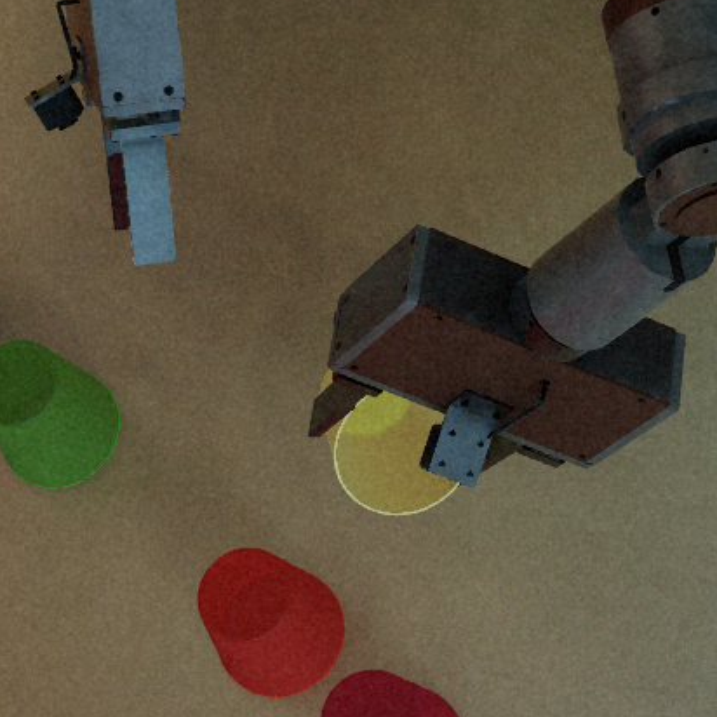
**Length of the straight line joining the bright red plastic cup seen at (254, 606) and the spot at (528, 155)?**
The distance from the bright red plastic cup seen at (254, 606) to the spot at (528, 155) is 34 cm.

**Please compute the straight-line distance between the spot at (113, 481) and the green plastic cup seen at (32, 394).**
The straight-line distance between the spot at (113, 481) and the green plastic cup seen at (32, 394) is 9 cm.

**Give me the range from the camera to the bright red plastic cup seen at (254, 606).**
Seen from the camera, the bright red plastic cup seen at (254, 606) lies at a depth of 133 cm.

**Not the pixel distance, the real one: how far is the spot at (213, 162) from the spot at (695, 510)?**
In the real scene, the spot at (213, 162) and the spot at (695, 510) are separated by 38 cm, point to point.

